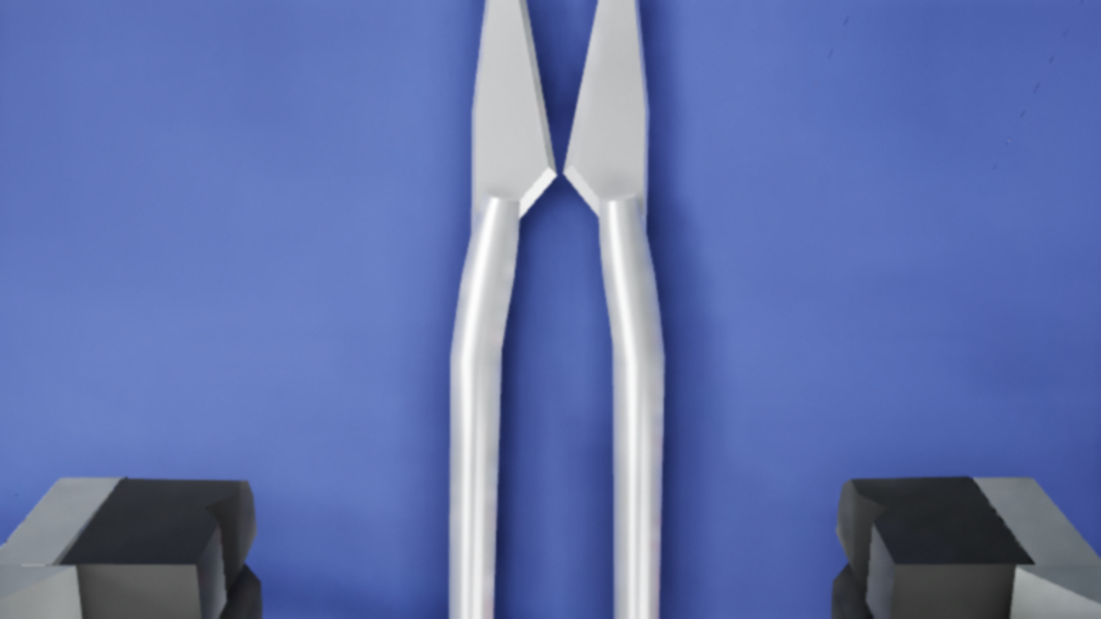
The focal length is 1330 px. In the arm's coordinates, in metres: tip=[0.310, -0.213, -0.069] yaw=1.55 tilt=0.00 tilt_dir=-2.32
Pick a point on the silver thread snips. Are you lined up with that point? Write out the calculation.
Silver thread snips: at (501, 85)
Where the gripper would land: (548, 419)
Error right in the picture ≈ -0.004 m
Error up in the picture ≈ 0.036 m
Picture right, in the arm's axes = (cos(yaw), sin(yaw)) = (cos(1.55), sin(1.55)) = (0.021, 1.000)
Picture up, in the arm's axes = (-sin(yaw), cos(yaw)) = (-1.000, 0.021)
Move = error right * picture right + error up * picture up = -0.004 * (0.021, 1.000) + 0.036 * (-1.000, 0.021) = (-0.036, -0.003) m
Goal = tip + move = (0.310, -0.213) + (-0.036, -0.003) = (0.274, -0.216) m
Length of the move = sqrt((-0.036)^2 + (-0.003)^2) = 0.036 m
Lined up (within 0.02 m)? 0.036 >= 0.02, so no
